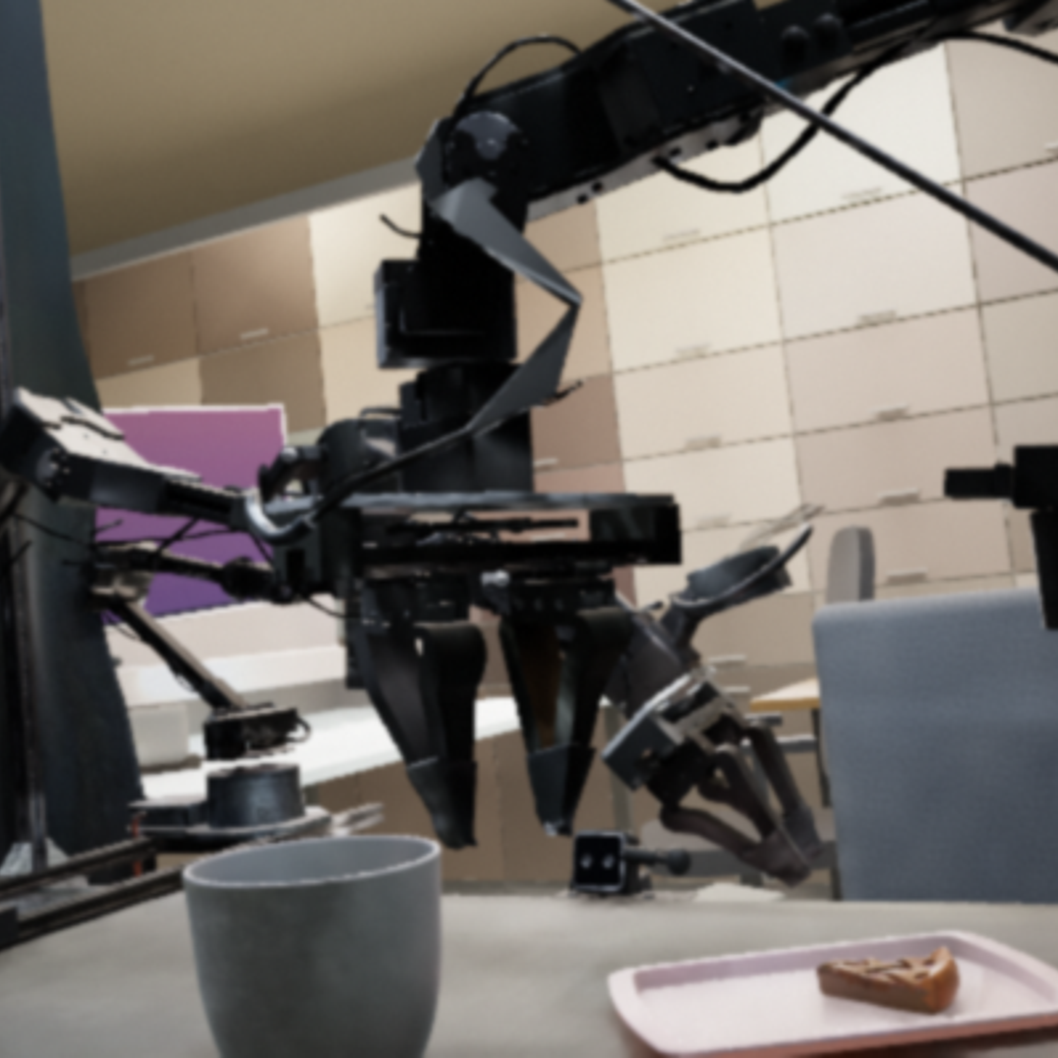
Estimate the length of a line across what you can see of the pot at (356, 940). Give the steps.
True span ≈ 11.4 cm
Edges: (193, 946), (442, 946)
Span in pixels = 442 − 193 = 249 px
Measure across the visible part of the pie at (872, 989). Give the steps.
True span ≈ 7.0 cm
Edges: (825, 995), (959, 978)
Span in pixels = √((959 − 825)² + (995 − 978)²) = 135 px
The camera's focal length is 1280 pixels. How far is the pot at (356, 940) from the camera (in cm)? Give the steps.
Depth = focal length × true span / span in pixels = 1280 × 11.4 / 249 = 58.6 cm
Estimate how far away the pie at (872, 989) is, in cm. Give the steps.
Depth = focal length × true span / span in pixels = 1280 × 7.0 / 135 = 66.4 cm
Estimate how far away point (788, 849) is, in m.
0.666
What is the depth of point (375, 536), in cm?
77.9
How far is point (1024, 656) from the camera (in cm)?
158.5
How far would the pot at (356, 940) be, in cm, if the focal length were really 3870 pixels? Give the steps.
Depth = focal length × true span / span in pixels = 3870 × 11.4 / 249 = 177.2 cm
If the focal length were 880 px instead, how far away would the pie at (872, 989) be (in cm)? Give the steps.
Depth = focal length × true span / span in pixels = 880 × 7.0 / 135 = 45.6 cm
